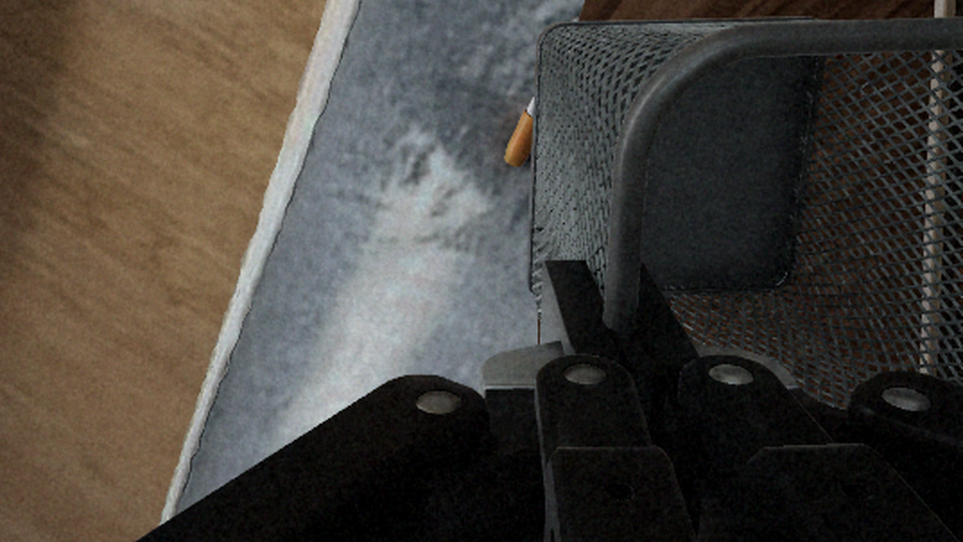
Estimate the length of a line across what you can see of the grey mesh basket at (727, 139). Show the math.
Physical size ≈ 8.6 cm
Edges: (529, 212), (955, 212)
Apparent size = 955 − 529 = 426 px
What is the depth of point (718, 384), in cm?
12.4
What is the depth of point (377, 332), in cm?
107.1
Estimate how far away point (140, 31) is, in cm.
163.7
